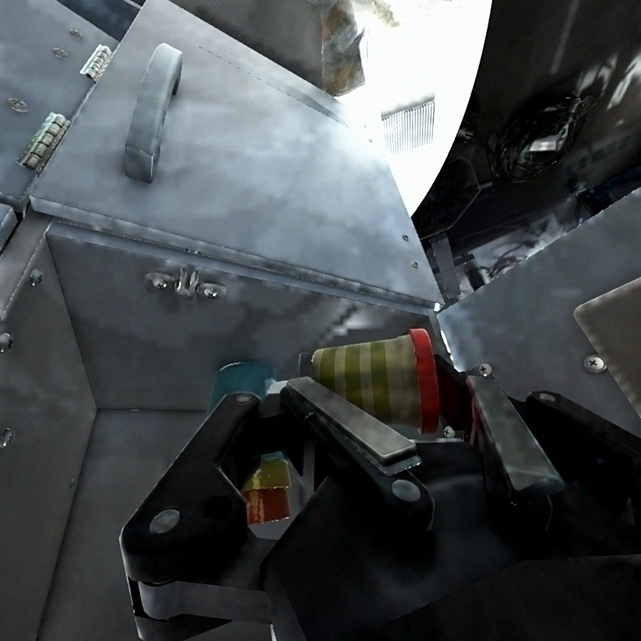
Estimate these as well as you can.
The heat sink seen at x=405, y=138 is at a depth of 47.3 centimetres.
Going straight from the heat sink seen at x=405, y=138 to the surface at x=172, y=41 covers 34.7 centimetres.
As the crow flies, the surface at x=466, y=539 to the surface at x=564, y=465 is 7.7 centimetres.
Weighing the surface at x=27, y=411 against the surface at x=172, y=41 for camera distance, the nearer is the surface at x=27, y=411.
